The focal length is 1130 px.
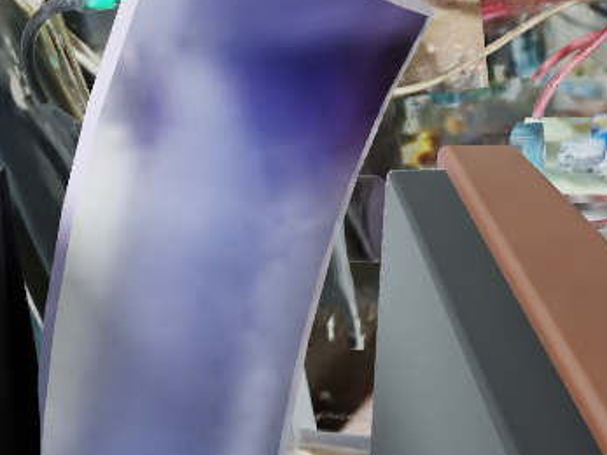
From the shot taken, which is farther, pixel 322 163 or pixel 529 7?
pixel 529 7

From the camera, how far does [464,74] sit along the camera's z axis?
409 mm

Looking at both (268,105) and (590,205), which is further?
(590,205)

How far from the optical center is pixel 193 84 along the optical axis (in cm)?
5.4

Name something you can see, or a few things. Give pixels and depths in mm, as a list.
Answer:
- blue strip [231, 175]: 56 mm

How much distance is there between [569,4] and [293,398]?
325 millimetres

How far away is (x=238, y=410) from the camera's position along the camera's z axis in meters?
0.062

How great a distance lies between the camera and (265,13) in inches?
2.09

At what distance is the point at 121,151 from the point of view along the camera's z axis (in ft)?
0.182

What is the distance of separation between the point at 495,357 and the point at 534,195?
0.048 feet

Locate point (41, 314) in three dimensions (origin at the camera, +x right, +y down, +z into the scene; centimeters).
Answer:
(-10.5, 3.5, 44.8)

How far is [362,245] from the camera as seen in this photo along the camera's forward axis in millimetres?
413

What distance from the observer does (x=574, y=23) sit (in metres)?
0.426

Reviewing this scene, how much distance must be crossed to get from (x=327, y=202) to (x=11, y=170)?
0.431 metres

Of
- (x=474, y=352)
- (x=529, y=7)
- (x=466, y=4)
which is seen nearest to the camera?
(x=474, y=352)

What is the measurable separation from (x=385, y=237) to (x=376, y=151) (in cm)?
39.0

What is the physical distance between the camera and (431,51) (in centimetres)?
40.9

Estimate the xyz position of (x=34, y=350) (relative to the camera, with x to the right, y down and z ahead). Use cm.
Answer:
(-1.5, 0.7, 6.2)
